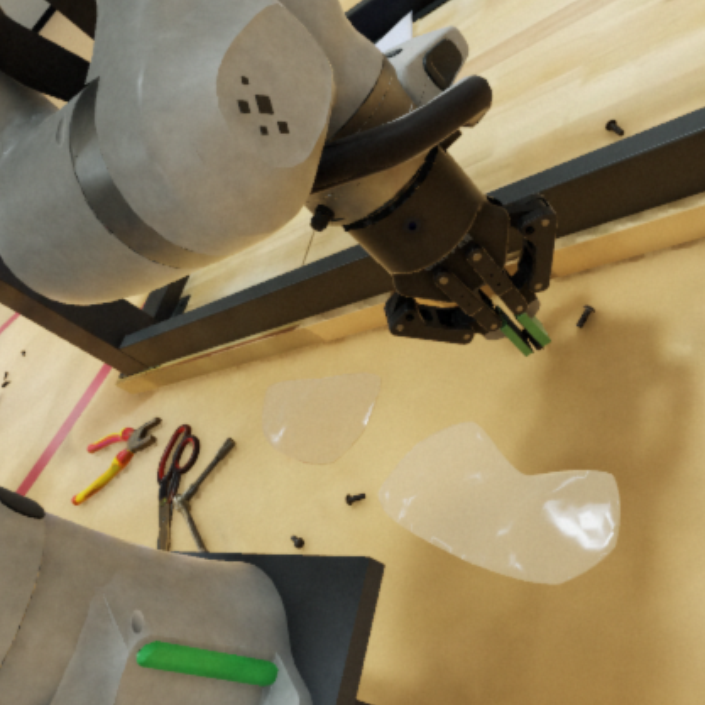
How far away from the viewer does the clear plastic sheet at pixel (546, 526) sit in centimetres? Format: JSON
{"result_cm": 51.5}
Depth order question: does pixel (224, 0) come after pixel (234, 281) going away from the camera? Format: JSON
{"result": false}
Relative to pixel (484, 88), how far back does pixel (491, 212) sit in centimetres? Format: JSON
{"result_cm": 6.1}
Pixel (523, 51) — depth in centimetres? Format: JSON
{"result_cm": 81.4}
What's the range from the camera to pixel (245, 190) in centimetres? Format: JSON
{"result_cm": 27.5}
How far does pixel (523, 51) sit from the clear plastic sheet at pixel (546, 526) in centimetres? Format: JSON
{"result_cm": 55.8}
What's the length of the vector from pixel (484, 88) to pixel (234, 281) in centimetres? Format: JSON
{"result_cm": 71.9}
